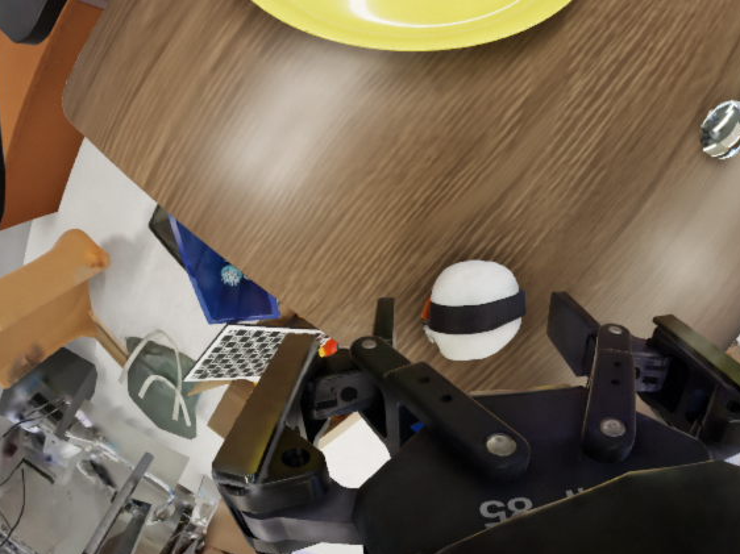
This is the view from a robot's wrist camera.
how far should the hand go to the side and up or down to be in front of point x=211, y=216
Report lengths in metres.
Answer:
Correction is 0.125 m to the left and 0.040 m up.
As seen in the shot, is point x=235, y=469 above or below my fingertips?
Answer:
Point x=235, y=469 appears below the fingertips in the shot.
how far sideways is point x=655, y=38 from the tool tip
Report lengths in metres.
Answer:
Around 0.101 m to the right.
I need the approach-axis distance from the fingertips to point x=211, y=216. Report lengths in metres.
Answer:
About 0.020 m, forward only.
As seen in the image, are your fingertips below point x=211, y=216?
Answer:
Yep.
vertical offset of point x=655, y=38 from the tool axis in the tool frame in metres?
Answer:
0.137 m up relative to the gripper axis.
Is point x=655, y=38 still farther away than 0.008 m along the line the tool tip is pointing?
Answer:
Yep.
